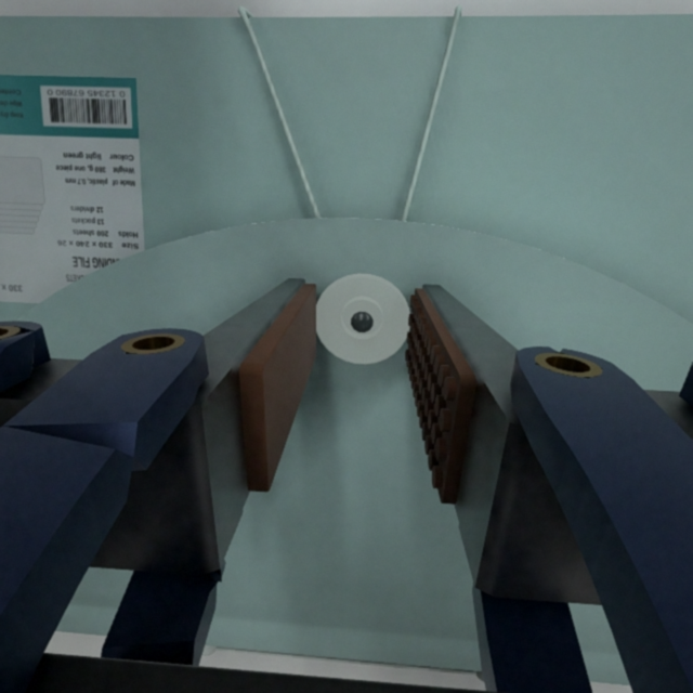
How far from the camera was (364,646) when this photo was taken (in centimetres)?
16.1

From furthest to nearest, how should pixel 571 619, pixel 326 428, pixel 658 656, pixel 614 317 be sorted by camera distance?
pixel 326 428, pixel 614 317, pixel 571 619, pixel 658 656

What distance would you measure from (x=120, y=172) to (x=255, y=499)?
12.0cm

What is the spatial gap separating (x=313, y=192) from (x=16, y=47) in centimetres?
10.7

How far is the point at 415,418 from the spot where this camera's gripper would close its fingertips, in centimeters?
3.6

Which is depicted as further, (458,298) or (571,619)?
(458,298)

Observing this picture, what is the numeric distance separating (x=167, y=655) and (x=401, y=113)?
139 mm

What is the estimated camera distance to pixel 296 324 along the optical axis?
7.2 centimetres

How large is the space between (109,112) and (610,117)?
0.16m

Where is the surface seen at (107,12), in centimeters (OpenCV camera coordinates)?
(-9.5, -13.3, 15.4)

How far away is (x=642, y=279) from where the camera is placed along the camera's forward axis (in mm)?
126

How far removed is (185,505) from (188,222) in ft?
0.38

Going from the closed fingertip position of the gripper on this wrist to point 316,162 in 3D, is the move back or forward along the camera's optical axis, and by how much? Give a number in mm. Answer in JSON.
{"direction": "forward", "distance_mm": 27}

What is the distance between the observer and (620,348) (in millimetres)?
102

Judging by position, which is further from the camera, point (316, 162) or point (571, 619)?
point (316, 162)

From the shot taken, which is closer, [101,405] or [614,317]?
[101,405]

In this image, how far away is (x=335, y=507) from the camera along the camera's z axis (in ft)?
0.43

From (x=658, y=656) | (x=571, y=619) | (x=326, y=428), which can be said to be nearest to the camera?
(x=658, y=656)

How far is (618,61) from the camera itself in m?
0.12

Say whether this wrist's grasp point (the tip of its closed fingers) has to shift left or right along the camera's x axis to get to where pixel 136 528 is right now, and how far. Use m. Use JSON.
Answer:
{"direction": "left", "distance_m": 0.027}

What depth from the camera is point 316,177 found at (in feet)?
0.42

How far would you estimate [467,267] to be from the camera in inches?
3.83

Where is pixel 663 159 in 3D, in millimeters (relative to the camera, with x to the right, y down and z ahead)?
(97, -57, 119)

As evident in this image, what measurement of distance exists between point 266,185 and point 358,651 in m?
0.19

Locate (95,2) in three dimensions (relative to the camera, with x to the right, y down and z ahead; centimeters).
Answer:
(-10.0, -13.6, 15.4)

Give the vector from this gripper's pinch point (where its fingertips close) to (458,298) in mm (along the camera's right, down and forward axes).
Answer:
(25, -7, 1)

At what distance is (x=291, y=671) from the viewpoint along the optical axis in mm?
204
